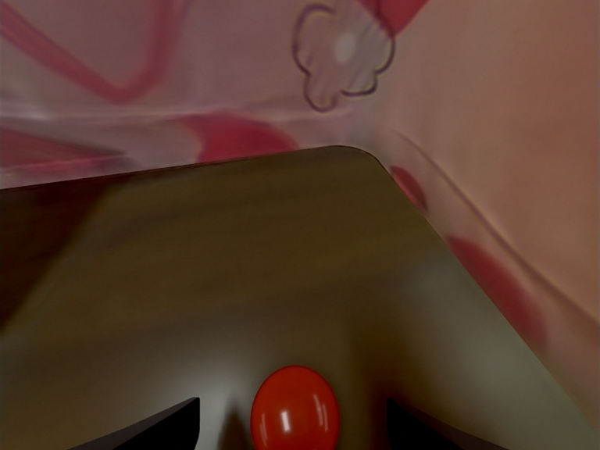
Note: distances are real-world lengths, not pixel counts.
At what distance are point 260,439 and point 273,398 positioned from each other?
15 millimetres

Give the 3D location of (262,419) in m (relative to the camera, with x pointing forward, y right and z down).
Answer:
(0.105, -0.016, 0.083)

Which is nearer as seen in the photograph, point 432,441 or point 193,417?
point 432,441

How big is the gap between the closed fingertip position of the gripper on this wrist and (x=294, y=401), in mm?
17

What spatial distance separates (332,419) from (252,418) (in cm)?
3.5

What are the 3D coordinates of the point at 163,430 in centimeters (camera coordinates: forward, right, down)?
(6.8, -3.7, 5.7)

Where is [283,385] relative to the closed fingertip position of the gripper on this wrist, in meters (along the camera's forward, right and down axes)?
(0.021, -0.005, 0.003)

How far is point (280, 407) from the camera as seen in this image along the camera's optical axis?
106mm

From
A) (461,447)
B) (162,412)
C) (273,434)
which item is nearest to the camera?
(461,447)

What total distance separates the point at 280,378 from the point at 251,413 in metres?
0.018

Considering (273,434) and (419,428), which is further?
(273,434)

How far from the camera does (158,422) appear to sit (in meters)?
0.066

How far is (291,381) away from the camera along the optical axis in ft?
0.373

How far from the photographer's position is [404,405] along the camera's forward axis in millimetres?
80

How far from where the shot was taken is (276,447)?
0.099m

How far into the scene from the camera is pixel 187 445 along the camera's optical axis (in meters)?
0.081

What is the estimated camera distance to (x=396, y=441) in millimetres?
83

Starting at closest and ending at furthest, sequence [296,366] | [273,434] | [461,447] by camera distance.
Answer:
[461,447] < [273,434] < [296,366]

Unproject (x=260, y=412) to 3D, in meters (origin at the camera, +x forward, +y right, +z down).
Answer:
(0.107, -0.017, 0.081)

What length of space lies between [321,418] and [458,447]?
2.65 inches

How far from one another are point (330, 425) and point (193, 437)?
0.054 meters

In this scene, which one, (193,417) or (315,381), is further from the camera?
(315,381)

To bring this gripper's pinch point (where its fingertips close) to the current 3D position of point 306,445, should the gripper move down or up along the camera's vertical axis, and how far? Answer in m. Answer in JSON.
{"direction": "down", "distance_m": 0.018}

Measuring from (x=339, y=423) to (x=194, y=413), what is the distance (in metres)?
0.061

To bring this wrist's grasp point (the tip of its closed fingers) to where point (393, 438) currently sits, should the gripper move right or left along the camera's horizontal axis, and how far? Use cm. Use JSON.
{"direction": "right", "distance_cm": 3.5}

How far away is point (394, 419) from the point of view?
8.5 cm

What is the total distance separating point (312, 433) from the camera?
101 mm
